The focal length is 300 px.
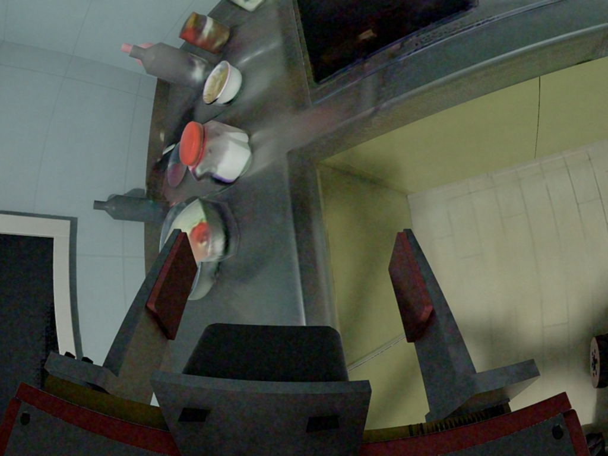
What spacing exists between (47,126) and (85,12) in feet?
1.25

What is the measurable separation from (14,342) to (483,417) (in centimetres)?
94.3

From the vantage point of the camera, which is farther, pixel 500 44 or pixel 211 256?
pixel 211 256

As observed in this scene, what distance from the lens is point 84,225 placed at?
0.71 meters

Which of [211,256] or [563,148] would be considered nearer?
[211,256]

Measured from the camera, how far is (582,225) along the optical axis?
68.5cm

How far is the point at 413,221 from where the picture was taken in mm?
1131

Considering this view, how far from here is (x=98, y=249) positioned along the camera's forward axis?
28.80 inches

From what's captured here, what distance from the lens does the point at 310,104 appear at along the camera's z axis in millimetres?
487

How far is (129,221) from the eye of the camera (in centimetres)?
82.6

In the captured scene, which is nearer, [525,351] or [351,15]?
[351,15]

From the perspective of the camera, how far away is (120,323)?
0.73 meters

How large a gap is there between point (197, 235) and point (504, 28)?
2.038 ft

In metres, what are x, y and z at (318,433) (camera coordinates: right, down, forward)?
(0.002, 0.024, 0.029)

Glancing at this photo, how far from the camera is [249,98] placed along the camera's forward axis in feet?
2.01

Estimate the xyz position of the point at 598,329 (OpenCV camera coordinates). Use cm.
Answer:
(99.7, 34.4, 60.0)

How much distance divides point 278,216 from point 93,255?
61.6 centimetres
